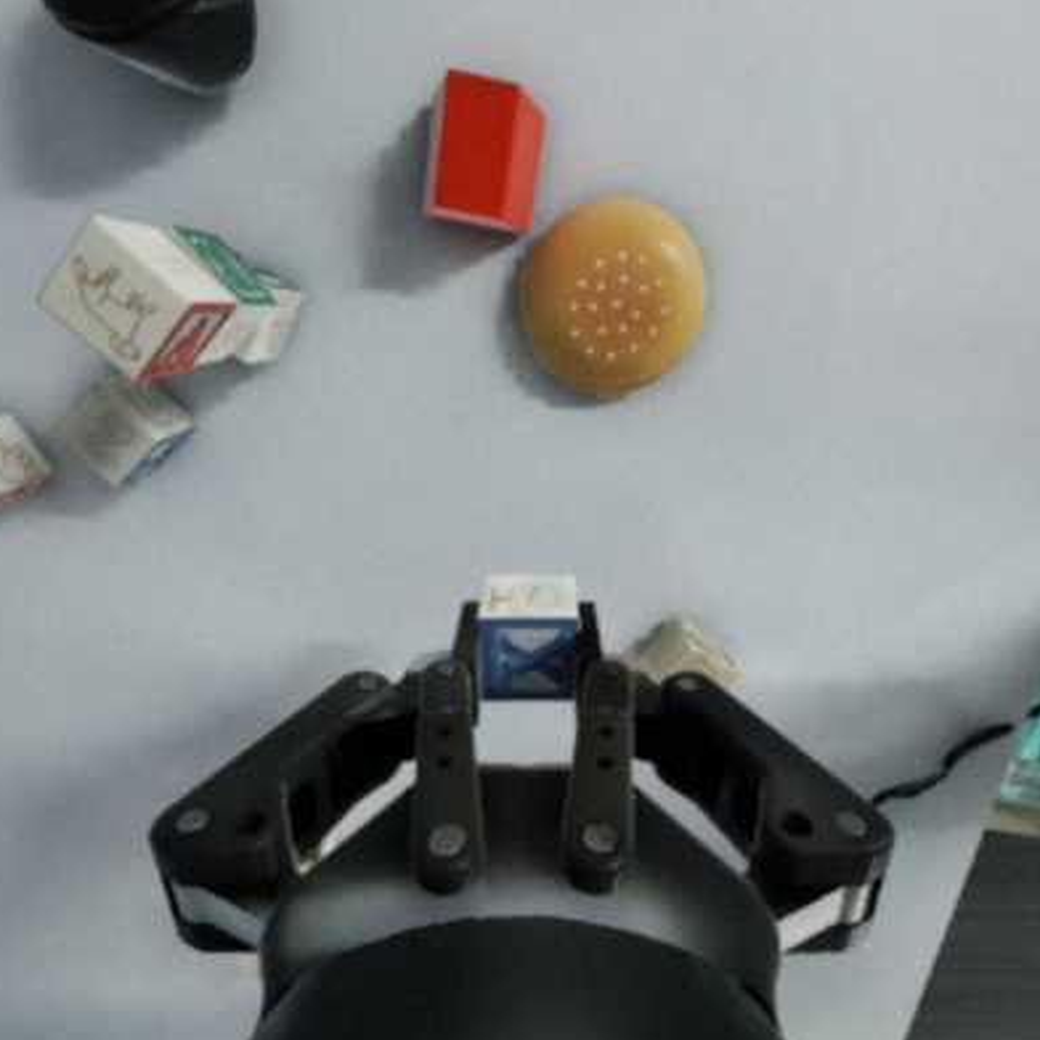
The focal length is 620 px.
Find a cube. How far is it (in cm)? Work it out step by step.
Pixel: (531, 638)
Edge pixels: (527, 575), (527, 700)
Size in the image = 700 - 575 = 125 px
Physical size ≈ 3.9 cm
Distance = focal length * physical size / size in the image = 620 * 3.9 / 125 = 19.3 cm
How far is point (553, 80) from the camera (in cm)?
22.4
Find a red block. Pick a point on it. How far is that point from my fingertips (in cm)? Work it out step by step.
Where the fingertips would meet: pixel (528, 629), depth ≈ 20.4 cm
Red block: pixel (505, 131), depth ≈ 20.2 cm
Forward = object depth - fingertip depth = 20.2 - 20.4 = -0.2 cm
Right of the fingertips ≈ -0.8 cm
Down from the fingertips ≈ -16.2 cm
Straight-line distance = sqrt(forward^2 + right^2 + down^2) = sqrt((-0.2)^2 + (-0.8)^2 + (-16.2)^2) = 16.2 cm
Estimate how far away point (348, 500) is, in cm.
28.1
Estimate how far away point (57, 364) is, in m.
0.26
